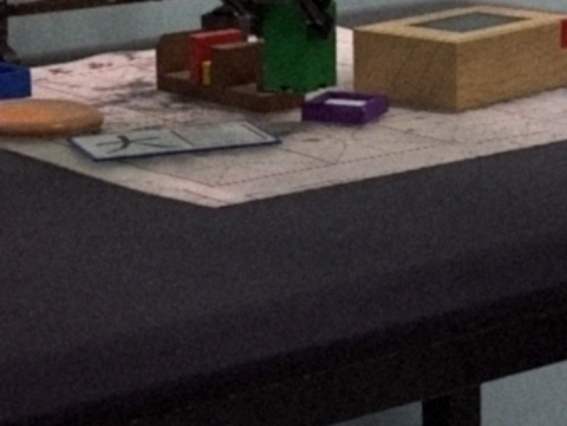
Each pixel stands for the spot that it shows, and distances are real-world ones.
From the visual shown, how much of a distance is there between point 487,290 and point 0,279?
0.273m

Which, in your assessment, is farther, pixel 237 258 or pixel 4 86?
pixel 4 86

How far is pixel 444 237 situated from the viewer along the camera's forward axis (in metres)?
1.405

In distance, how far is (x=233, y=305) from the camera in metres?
1.274

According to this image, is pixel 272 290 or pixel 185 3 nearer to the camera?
pixel 272 290

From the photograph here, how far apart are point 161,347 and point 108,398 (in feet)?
0.212

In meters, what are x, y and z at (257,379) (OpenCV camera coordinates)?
(-0.013, 0.085, 1.213)

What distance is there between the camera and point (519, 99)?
1805 millimetres

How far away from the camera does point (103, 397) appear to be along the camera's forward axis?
1157 mm

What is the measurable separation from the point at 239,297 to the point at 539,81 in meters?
0.594

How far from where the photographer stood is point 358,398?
131.9cm

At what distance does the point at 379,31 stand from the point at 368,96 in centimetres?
6.9

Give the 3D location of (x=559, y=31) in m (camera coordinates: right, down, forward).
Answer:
(0.214, -0.141, 1.828)

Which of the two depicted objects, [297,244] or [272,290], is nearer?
[272,290]

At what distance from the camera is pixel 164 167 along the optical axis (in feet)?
5.247

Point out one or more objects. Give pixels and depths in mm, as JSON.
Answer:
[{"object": "card", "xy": [150, 147], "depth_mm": 1637}, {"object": "case", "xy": [524, 56], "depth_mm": 1801}, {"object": "wooden box lid", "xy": [492, 22], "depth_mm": 1824}]

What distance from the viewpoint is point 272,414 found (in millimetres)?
1283

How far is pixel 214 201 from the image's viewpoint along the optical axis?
1.499 meters
